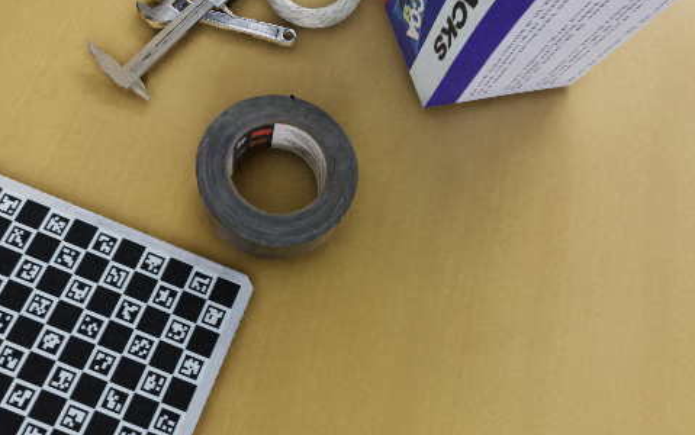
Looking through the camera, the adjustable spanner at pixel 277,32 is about 484 mm away.
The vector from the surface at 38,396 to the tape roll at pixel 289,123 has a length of 269 mm.
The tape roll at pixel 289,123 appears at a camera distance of 413 mm.
